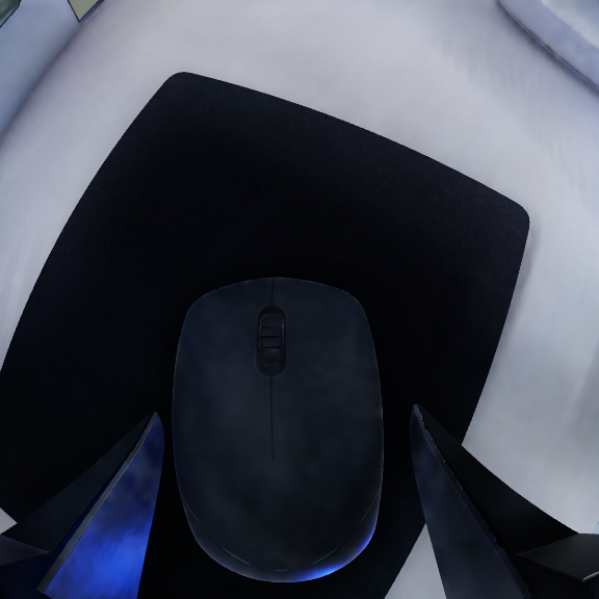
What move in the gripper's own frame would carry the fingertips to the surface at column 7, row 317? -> 0.124 meters left, 0.018 meters up, 0.035 meters forward.
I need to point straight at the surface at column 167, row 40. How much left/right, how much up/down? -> 0.066 meters left, 0.131 meters up.
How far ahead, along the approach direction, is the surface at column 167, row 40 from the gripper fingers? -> 0.132 meters.
